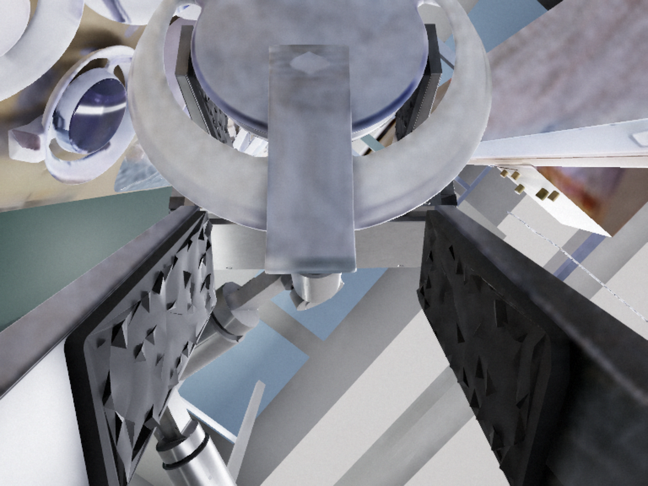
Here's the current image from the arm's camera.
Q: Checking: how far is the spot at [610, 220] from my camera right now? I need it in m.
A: 0.618 m or so.
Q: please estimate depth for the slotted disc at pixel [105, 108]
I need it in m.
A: Depth: 0.380 m.
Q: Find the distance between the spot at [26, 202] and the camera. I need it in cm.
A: The depth is 43.2 cm.
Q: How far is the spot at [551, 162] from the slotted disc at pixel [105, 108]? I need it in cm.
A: Estimated: 51.8 cm.
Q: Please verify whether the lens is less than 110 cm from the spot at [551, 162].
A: Yes
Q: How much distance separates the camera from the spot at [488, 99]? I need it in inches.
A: Roughly 6.0 in from the viewpoint.
